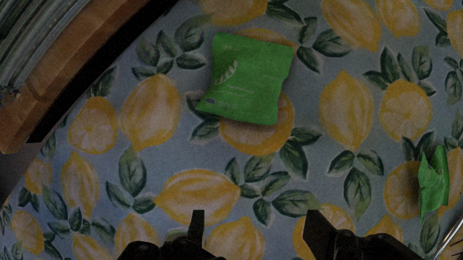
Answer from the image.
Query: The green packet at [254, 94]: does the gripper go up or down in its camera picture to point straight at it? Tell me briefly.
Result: Go up.
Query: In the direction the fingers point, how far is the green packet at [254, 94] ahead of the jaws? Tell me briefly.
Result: About 0.10 m, forward only.
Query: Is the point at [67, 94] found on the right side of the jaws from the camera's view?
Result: Nope
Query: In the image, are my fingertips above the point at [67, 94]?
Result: Nope.
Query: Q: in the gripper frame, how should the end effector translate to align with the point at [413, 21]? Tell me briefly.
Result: Slide 0.23 m right and 0.20 m up.
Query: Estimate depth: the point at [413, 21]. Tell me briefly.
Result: 0.22 m, roughly.
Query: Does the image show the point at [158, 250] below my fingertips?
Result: Yep.
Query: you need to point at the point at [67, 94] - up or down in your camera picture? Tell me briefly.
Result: Go up.
